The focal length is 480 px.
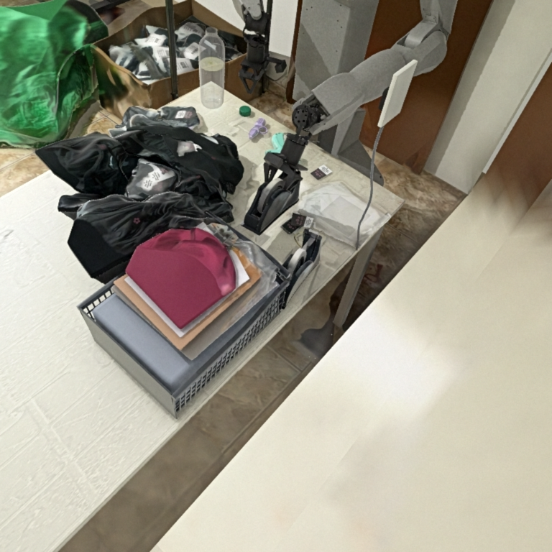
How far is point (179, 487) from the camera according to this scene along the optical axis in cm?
171.4

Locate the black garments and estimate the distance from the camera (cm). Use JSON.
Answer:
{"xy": [95, 238], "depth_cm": 112.8}

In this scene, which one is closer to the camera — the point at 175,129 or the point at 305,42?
the point at 175,129

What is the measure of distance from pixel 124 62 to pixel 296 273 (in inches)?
81.36

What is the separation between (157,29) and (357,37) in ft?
5.57

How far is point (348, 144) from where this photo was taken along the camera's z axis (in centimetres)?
212.8

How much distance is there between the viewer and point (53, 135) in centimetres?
261.6

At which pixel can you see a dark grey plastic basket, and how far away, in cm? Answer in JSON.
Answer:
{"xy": [100, 336], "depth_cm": 109.7}

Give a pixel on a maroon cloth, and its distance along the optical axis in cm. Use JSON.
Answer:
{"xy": [185, 274], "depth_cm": 104.5}

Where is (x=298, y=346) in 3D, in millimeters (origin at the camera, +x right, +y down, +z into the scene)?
(98, 305, 2079)

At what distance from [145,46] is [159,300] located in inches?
86.27

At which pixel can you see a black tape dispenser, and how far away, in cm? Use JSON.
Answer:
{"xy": [256, 217], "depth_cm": 131.5}

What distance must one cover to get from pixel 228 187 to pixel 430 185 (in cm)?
164.7

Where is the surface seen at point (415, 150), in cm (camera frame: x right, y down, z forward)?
(78.0, -70.4, 270.4)

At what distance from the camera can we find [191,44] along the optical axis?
2713mm

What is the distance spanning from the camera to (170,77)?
2.48 metres

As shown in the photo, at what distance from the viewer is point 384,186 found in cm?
270.8

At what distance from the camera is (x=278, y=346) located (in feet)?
6.79

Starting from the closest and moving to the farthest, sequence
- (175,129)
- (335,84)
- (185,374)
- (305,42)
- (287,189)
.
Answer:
(185,374) → (335,84) → (287,189) → (175,129) → (305,42)

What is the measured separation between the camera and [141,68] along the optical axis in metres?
2.65

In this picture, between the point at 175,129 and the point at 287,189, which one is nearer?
the point at 287,189
